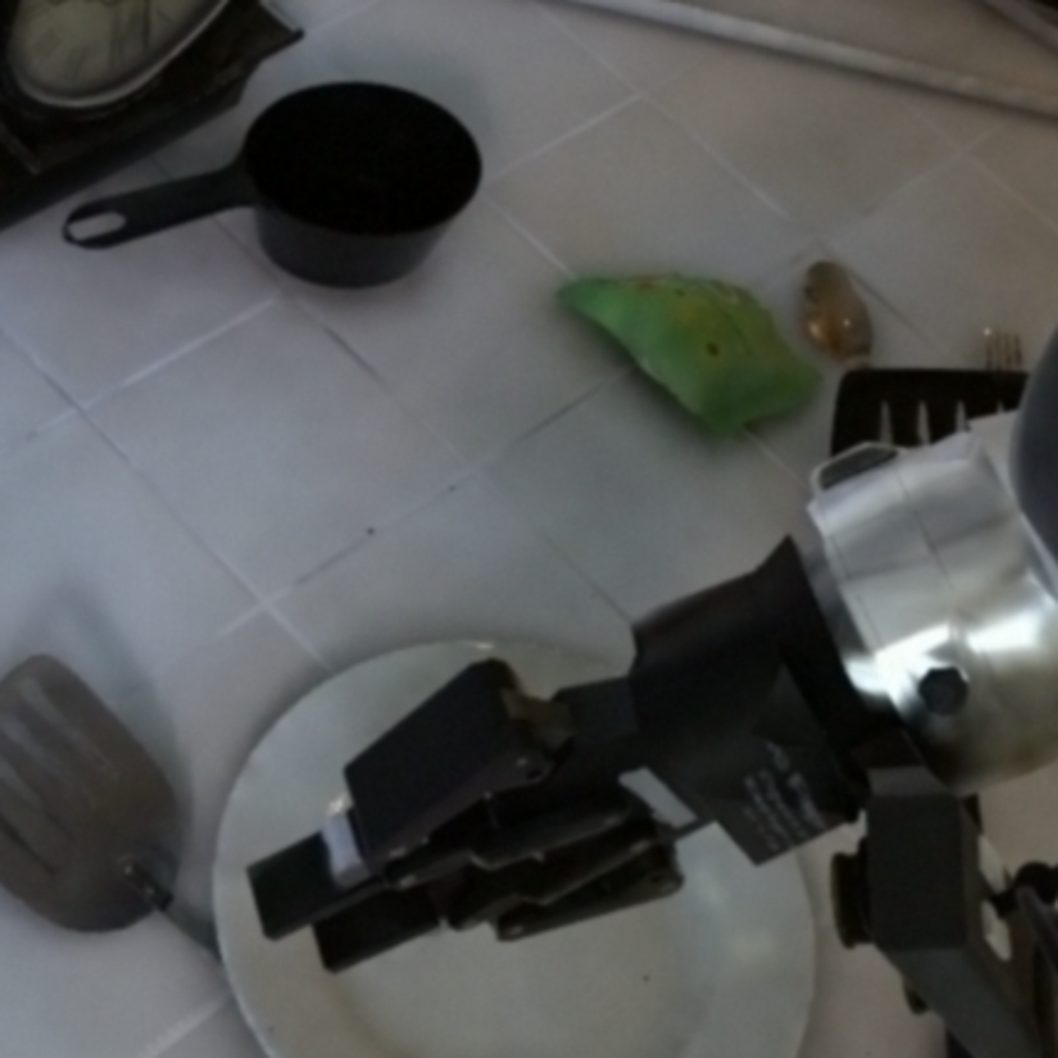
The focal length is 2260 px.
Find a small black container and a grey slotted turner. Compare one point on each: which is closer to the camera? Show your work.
Small black container: pixel (344, 226), depth ≈ 97.0 cm
Grey slotted turner: pixel (132, 834), depth ≈ 77.0 cm
Comparison: 77.0 < 97.0
Closer to the camera: grey slotted turner
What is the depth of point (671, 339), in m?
0.94
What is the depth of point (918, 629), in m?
0.56
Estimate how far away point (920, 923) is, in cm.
50.8
